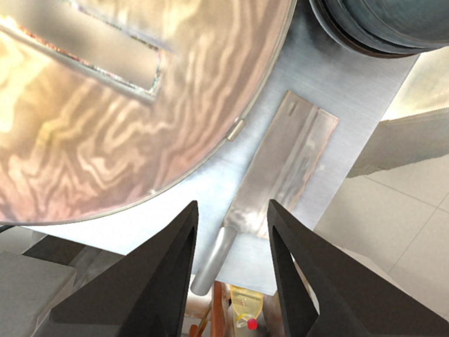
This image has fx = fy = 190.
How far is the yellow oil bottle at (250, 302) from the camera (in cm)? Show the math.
Physical span ~ 16.6 cm
Edge pixels: (232, 306), (263, 301)
Span in the image = sqrt((263 - 232)**2 + (306 - 301)**2) = 31 px
Depth = focal length * physical span / span in the image = 190 * 16.6 / 31 = 101.7 cm
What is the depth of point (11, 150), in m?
0.163
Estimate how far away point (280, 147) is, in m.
0.256
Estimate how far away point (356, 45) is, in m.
0.166
